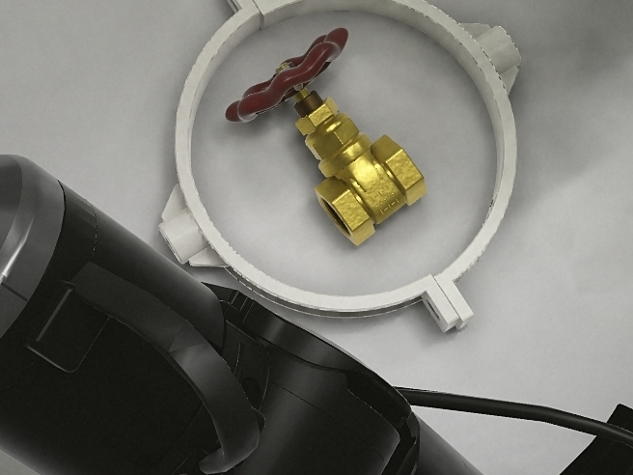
What's the camera depth reading for the white pipe clamp at (180, 236)? (in mm)

743 millimeters

What's the camera depth reading for point (450, 416)? (in mm)

753 millimeters

What's the camera depth reading for the brass valve at (372, 175)? (in mm)

742 millimeters

